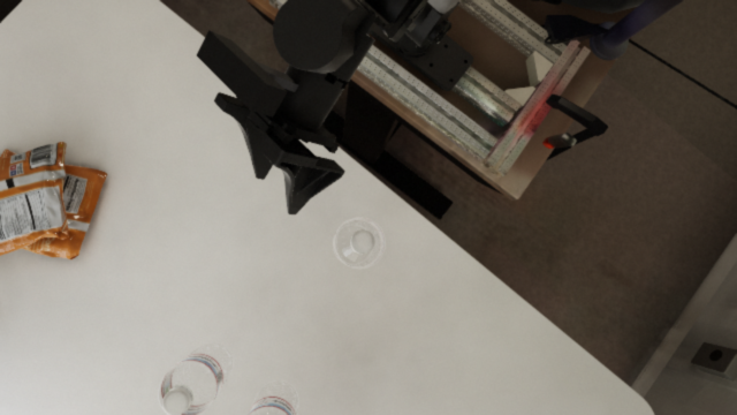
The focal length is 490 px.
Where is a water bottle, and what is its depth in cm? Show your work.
Position in the image: (207, 370)
Opposite edges: (178, 362), (215, 398)
Size in the image = sqrt((215 - 178)**2 + (398 - 362)**2) = 52 px
Actual size ~ 6.1 cm
Distance = focal length * actual size / size in the image = 490 * 6.1 / 52 = 57.5 cm
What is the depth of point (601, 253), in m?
1.575
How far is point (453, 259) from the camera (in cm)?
77.3
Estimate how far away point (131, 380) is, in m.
0.714
